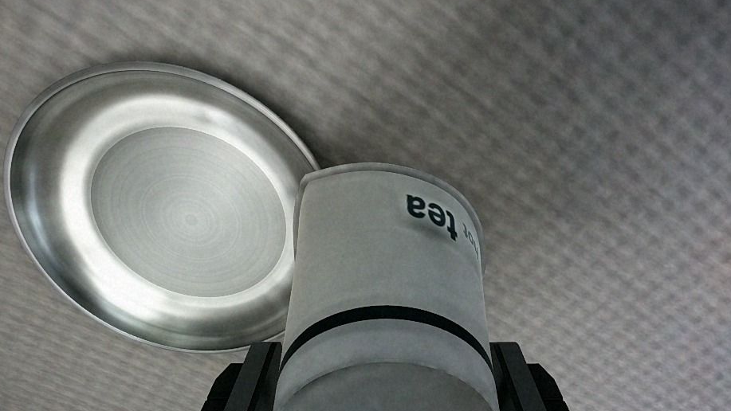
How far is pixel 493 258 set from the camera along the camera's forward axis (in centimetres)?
19.4

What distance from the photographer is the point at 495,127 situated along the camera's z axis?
167 millimetres

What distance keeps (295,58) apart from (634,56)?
0.425 feet

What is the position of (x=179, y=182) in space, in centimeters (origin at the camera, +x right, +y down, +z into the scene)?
(-8.0, -1.0, 18.2)

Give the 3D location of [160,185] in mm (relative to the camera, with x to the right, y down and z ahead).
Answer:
(-89, -8, 183)

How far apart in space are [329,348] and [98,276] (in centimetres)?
16.8

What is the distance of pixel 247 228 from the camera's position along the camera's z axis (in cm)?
19.0

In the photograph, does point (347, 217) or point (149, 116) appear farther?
point (149, 116)

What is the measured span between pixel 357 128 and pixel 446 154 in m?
0.039

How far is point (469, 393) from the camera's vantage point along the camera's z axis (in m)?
0.083

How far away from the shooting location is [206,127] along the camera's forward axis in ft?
0.557

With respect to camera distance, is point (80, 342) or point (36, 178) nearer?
point (36, 178)

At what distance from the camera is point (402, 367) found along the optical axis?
81mm

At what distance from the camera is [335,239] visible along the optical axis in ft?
0.367

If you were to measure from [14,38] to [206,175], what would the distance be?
0.082 meters

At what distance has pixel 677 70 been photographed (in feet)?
0.508

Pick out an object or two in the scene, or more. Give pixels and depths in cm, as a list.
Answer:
- silver plate (87,166): 17.9 cm
